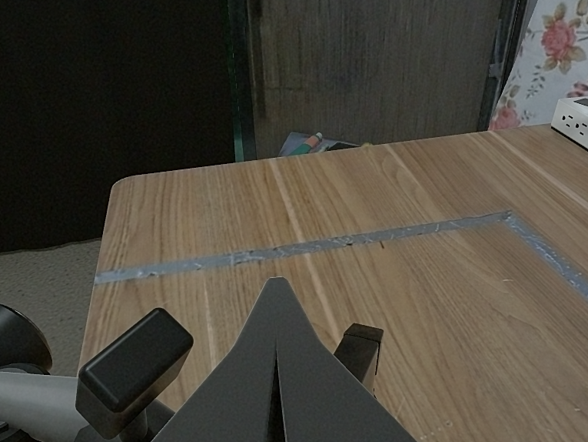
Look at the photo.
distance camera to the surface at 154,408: 0.266 meters
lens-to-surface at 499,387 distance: 0.383 meters
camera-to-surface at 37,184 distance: 1.828 meters
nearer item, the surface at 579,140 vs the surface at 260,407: the surface at 260,407
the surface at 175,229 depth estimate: 0.573 meters
